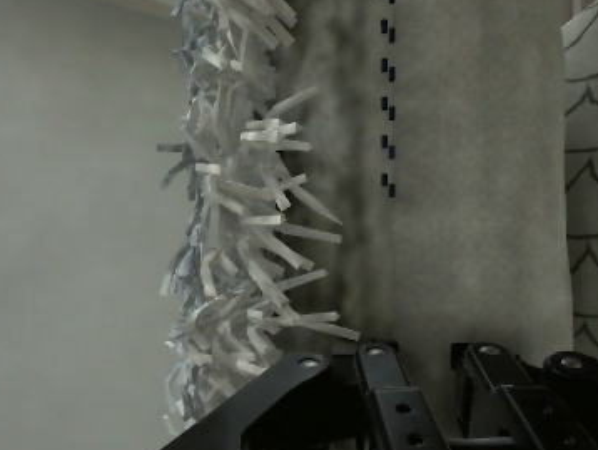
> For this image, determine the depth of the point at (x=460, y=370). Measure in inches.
Roughly 4.9 inches from the viewpoint.
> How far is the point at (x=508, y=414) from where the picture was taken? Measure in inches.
Roughly 3.6 inches.
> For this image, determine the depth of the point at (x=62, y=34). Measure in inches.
Looks like 19.7 inches.
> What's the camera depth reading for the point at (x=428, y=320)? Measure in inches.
It's about 5.1 inches away.
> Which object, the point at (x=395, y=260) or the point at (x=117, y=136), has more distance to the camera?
Probably the point at (x=117, y=136).
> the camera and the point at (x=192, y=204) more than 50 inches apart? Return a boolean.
False
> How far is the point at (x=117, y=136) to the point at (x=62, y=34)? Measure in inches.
I'd say 4.2 inches.
